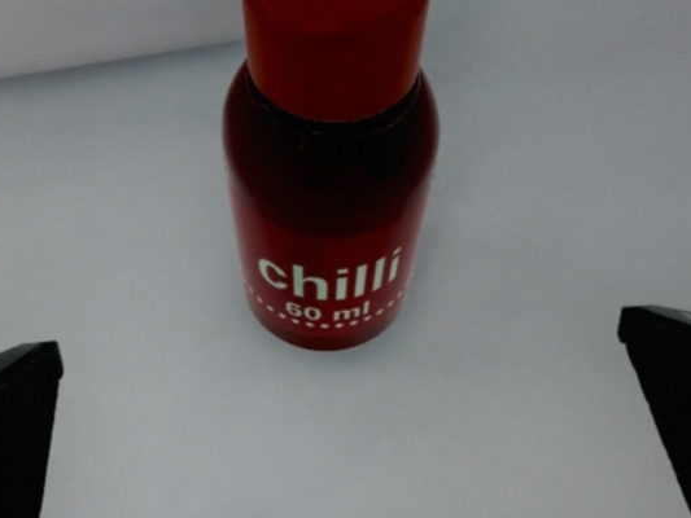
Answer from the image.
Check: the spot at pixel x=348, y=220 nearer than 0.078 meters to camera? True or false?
false
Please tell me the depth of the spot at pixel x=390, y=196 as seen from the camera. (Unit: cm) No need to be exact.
~14 centimeters
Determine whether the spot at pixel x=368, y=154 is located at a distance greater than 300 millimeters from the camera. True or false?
false
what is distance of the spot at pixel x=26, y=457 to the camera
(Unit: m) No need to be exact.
~0.09 meters
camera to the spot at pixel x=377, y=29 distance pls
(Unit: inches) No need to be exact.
~4 inches
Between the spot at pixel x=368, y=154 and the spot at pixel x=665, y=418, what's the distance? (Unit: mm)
~63 millimeters
